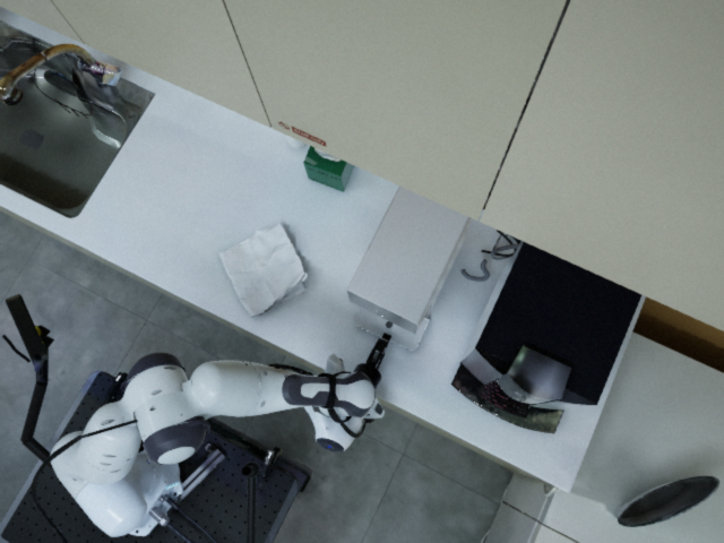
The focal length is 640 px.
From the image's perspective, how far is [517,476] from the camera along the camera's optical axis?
2271 mm

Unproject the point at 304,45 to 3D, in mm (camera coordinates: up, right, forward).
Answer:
(293, -74, 833)

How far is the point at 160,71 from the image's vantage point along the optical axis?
117.0 centimetres

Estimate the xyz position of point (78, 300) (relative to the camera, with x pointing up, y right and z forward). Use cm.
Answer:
(-12.1, -119.2, 269.4)

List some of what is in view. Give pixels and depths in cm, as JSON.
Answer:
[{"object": "green tissue box", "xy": [337, 177], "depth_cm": 175.3}, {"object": "white towel", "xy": [266, 266], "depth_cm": 178.4}, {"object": "faucet", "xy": [15, 96], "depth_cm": 173.3}]

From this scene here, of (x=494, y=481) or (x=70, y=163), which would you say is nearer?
(x=70, y=163)

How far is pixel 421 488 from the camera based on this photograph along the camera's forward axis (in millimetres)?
2449

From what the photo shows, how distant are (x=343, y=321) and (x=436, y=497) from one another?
104.7 cm

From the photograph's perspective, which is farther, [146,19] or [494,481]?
[494,481]

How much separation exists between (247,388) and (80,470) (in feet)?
1.238

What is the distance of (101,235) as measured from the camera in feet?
6.067

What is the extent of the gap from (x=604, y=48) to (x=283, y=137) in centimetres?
141.3

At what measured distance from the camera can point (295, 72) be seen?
36.08 inches

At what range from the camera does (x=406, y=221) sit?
1411 mm

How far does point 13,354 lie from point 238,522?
1.488 m

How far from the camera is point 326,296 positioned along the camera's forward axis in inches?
69.91

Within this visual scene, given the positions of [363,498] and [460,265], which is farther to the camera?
[363,498]

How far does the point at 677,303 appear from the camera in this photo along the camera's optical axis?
1029 millimetres
